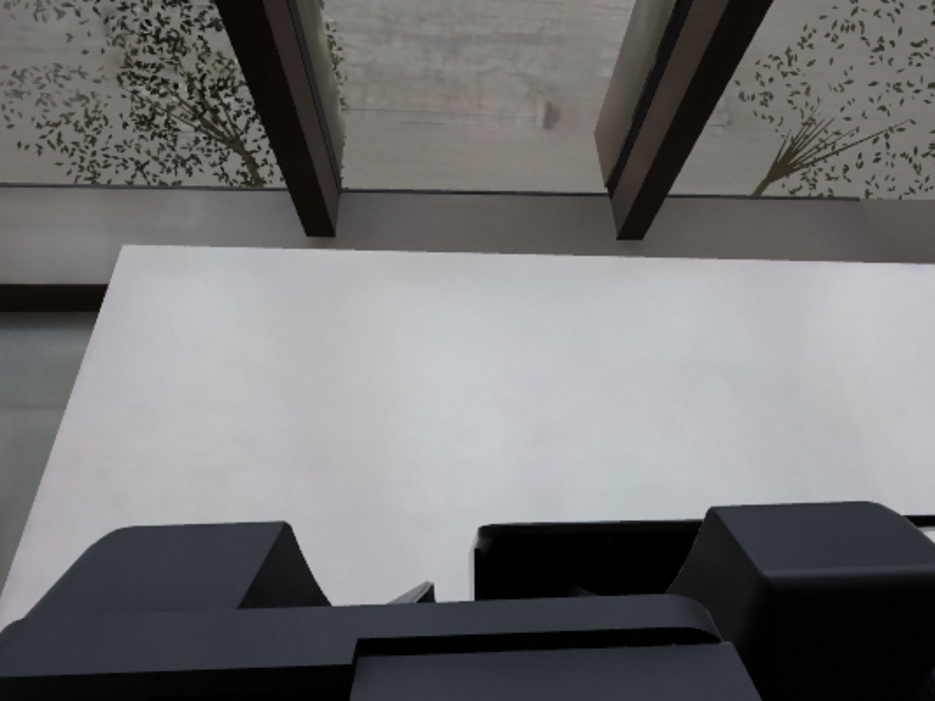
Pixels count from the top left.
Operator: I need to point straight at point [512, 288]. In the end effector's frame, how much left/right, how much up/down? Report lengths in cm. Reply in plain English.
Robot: To line the gripper up with point [512, 288] in its own frame, it should move 2.5 cm to the right and 2.4 cm up.
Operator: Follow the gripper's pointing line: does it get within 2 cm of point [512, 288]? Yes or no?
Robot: No.
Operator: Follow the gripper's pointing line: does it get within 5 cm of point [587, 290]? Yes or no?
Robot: No.
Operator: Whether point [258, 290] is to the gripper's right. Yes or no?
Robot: No.
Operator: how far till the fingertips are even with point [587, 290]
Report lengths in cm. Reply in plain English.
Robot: Counting only the direction the gripper points, point [587, 290] is ahead of the jaw tips by 25.4 cm.
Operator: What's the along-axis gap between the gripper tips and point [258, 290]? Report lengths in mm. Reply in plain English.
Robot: The remaining forward travel before the fingers are even with point [258, 290] is 241 mm.
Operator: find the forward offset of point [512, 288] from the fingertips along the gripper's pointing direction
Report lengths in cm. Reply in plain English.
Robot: To be level with point [512, 288], the gripper must still advance 25.2 cm.
